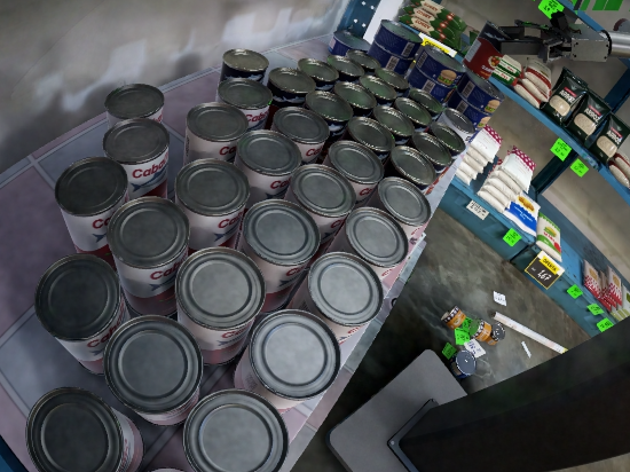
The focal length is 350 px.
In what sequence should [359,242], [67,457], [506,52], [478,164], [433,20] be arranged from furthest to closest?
[478,164] → [433,20] → [506,52] → [359,242] → [67,457]

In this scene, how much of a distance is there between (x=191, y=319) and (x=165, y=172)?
0.147 meters

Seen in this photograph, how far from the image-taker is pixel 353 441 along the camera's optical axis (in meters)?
0.732

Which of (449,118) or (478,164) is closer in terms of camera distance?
(449,118)

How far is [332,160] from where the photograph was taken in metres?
0.309

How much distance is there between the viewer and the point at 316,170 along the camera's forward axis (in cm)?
29.5

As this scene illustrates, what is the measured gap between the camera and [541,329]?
123.1 centimetres

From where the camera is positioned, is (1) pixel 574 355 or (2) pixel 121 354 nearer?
(2) pixel 121 354

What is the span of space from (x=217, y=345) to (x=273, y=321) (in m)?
0.044

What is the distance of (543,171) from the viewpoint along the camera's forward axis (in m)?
1.498

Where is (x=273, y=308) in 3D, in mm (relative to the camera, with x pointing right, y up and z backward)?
(-35, -61, -292)

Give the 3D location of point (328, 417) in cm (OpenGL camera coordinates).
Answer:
(3.2, -45.3, -79.9)

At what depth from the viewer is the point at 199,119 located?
287 millimetres

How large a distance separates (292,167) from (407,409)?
0.782m

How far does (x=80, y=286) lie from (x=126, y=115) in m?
0.163

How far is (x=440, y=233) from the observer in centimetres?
135.2

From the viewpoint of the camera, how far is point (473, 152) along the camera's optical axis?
1.218 metres
